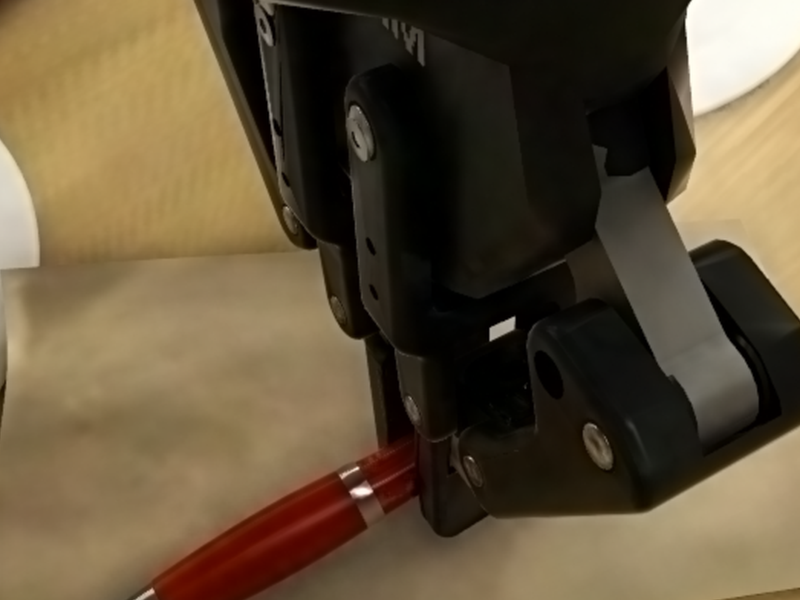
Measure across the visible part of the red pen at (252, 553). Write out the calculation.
Actual span ≈ 1.2 cm
Opposite edges: (236, 525), (271, 586)
Span in the image = √((271 − 236)² + (586 − 525)²) = 70 px
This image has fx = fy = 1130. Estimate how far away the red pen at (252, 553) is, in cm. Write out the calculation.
Distance from the camera = focal length × actual span ÷ span in the image = 1130 × 1.2 ÷ 70 = 19.4 cm
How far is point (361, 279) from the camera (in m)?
0.154
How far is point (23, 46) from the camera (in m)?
0.300
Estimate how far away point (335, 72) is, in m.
0.146
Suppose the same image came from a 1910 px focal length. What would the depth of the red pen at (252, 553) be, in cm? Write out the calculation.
Distance from the camera = focal length × actual span ÷ span in the image = 1910 × 1.2 ÷ 70 = 32.7 cm
